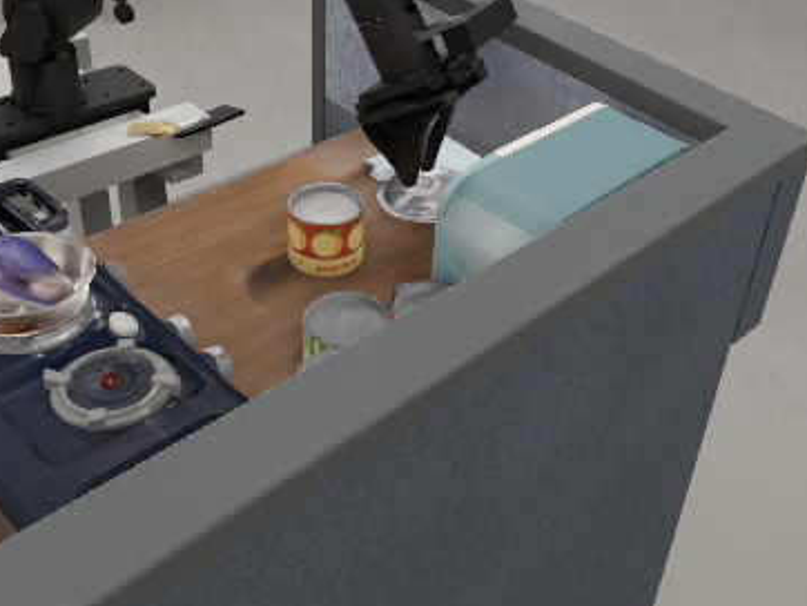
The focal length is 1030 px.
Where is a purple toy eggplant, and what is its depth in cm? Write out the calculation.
Position in the image: (16, 266)
Endpoints: (4, 293), (44, 254)
Span in the image = √((44 - 4)² + (293 - 254)²) = 56 px
Actual span ≈ 3.7 cm
Distance from the camera = focal length × actual span / span in the image = 1030 × 3.7 / 56 = 68.1 cm
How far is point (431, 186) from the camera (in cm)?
99.6
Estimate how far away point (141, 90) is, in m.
1.067
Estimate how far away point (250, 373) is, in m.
0.776
